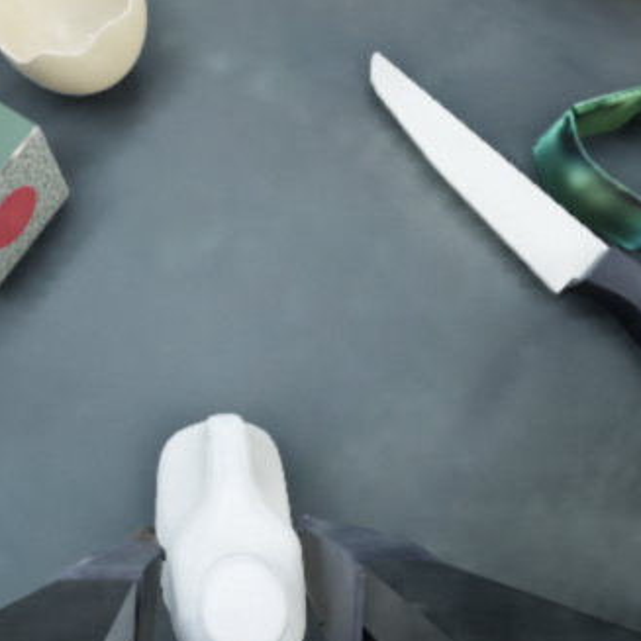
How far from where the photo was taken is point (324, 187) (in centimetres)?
18.0

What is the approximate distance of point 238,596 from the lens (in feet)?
0.276

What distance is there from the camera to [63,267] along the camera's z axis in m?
0.161

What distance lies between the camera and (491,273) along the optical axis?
0.183 m

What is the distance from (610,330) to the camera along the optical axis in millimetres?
185

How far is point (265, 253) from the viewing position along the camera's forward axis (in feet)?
0.566

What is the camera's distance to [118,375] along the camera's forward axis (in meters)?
0.158

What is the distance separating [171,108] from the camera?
0.177 meters

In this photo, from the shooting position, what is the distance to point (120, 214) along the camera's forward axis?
16.7cm
